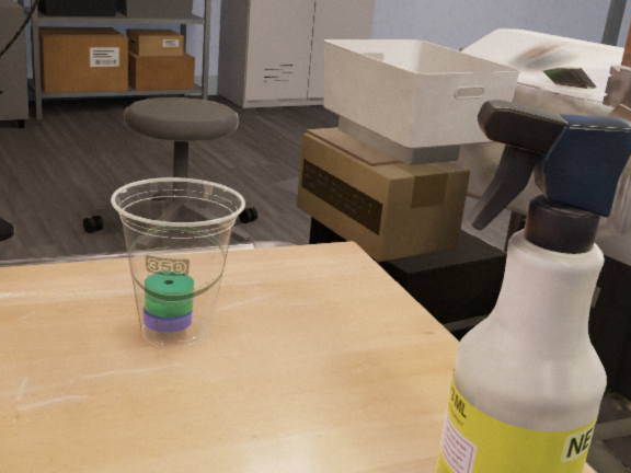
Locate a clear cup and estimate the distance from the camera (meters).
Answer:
(167, 283), 0.554 meters

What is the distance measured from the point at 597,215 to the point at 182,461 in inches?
10.93

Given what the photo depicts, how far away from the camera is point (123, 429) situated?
49.3 centimetres

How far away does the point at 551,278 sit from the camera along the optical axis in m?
0.335

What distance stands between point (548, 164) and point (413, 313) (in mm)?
360

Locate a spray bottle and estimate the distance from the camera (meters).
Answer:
(494,403), 0.351 meters

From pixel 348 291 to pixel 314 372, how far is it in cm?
13.9

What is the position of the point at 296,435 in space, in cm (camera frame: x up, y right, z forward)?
(-12.6, -1.2, 50.4)

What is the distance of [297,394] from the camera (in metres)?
0.546

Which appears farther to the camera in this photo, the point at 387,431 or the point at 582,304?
the point at 387,431

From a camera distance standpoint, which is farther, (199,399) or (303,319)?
(303,319)

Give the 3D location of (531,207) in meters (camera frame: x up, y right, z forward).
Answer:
(0.012, 0.092, 0.342)

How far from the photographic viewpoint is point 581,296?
1.117 feet

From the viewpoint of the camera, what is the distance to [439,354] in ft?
2.016

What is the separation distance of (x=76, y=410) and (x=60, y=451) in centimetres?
4.2

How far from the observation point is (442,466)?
389 mm

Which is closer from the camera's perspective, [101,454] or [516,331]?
[516,331]

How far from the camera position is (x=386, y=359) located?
60.0cm

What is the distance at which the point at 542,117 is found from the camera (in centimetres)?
32.1
